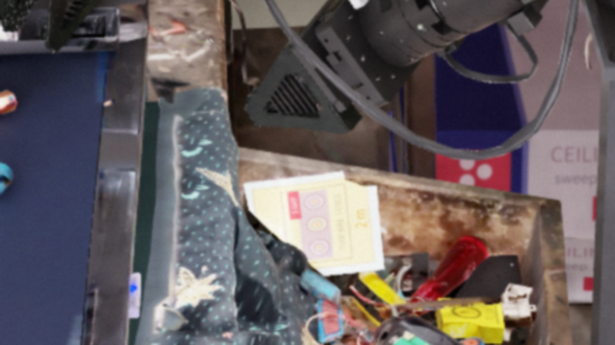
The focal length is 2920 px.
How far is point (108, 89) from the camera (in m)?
2.149
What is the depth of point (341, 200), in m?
2.385
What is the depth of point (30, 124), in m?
2.109
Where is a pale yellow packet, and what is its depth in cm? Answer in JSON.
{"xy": [290, 206], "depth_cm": 239.1}
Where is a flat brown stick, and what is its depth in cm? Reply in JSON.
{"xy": [442, 302], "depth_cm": 232.9}
